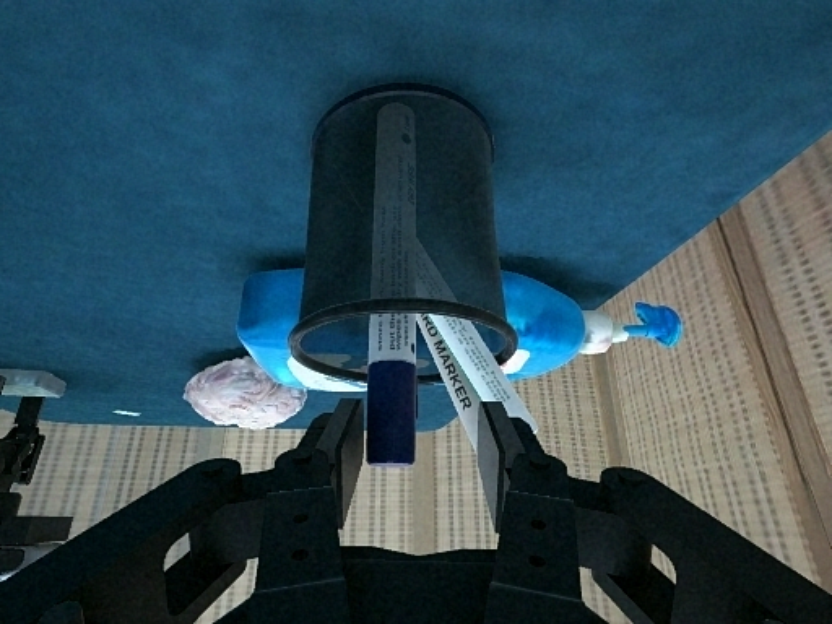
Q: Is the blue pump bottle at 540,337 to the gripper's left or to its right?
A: Right.
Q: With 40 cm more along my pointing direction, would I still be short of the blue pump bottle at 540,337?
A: No.
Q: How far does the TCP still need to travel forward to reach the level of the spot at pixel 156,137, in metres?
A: 0.083 m.
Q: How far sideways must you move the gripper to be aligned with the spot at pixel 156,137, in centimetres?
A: Left 11.9 cm.
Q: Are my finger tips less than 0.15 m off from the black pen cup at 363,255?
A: Yes.
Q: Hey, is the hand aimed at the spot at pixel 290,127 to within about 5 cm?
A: No.
